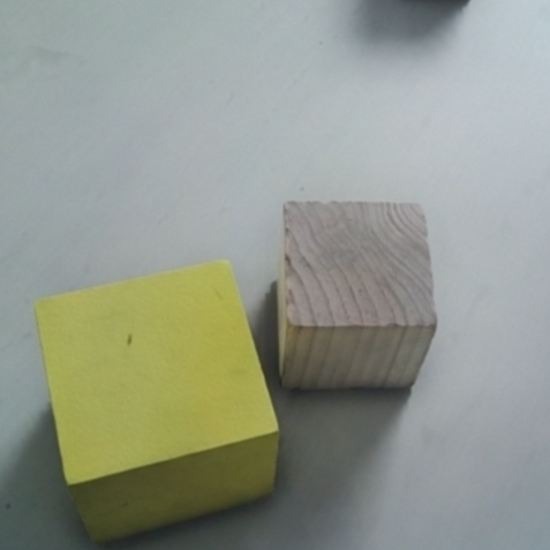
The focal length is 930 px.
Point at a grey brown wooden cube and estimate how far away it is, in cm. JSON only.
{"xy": [340, 295], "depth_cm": 30.3}
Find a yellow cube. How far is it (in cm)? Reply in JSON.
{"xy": [179, 408], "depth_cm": 26.5}
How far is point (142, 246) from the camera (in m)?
0.36
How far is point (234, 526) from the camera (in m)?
0.31
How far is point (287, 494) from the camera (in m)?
0.32
